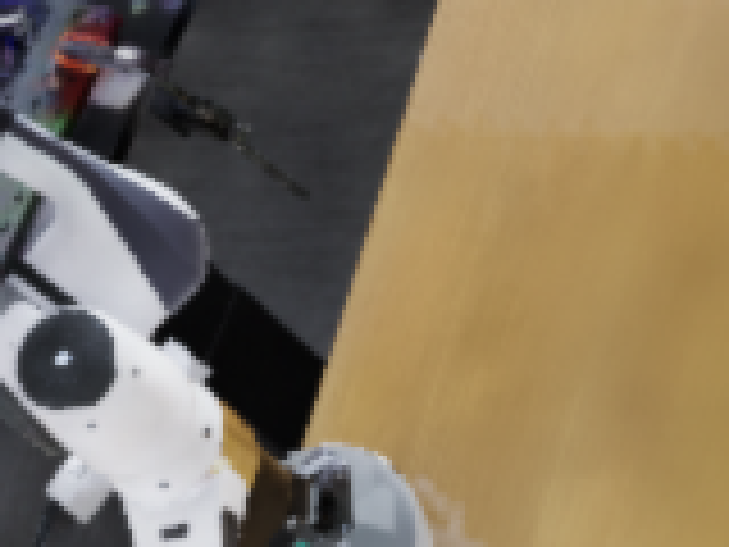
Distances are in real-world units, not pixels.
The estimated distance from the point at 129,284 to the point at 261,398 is 0.9 m.
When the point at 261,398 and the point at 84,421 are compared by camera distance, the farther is the point at 261,398.
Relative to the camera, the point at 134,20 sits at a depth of 4.8 m.
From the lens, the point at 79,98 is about 4.8 m away.
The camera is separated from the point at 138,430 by 4.1 m.
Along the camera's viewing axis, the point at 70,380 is 4.1 m out.
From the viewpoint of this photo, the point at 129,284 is 4.2 m away.
